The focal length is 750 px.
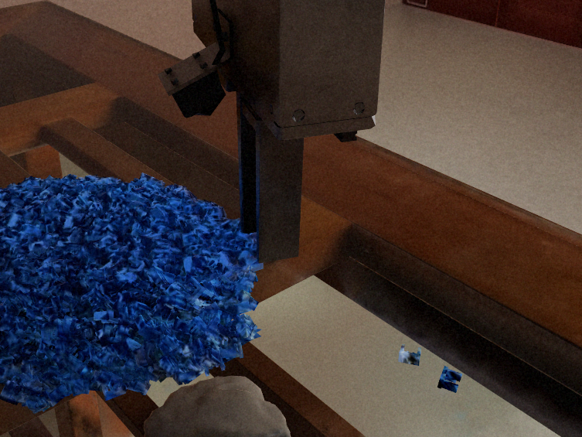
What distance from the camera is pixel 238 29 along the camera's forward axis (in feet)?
1.114

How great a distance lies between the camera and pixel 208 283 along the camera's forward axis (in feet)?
1.226

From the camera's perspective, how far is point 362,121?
31.4 cm

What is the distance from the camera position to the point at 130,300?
351mm

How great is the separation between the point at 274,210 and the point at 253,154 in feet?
0.123

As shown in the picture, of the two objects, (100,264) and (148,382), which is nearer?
(148,382)

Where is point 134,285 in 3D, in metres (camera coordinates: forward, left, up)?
(0.391, 0.082, -0.035)

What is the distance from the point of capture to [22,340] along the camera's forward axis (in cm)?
34.1

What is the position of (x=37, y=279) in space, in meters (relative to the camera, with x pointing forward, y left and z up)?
(0.381, 0.131, -0.032)

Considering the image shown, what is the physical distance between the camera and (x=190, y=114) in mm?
364

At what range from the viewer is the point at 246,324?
14.24 inches

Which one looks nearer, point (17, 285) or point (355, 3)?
point (355, 3)

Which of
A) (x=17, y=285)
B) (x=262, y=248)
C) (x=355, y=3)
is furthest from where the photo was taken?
(x=262, y=248)

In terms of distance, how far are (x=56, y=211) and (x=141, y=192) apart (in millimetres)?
53

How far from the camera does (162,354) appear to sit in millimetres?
343

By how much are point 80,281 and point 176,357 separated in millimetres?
61

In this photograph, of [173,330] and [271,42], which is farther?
[173,330]

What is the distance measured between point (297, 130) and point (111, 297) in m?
0.132

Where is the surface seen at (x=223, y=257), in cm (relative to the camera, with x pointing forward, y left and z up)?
(40.9, 3.7, -2.1)

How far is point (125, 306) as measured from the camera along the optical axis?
0.349m

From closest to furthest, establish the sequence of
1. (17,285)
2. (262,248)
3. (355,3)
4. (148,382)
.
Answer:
1. (355,3)
2. (148,382)
3. (17,285)
4. (262,248)

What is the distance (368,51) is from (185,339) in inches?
6.37

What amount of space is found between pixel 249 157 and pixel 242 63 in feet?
0.264
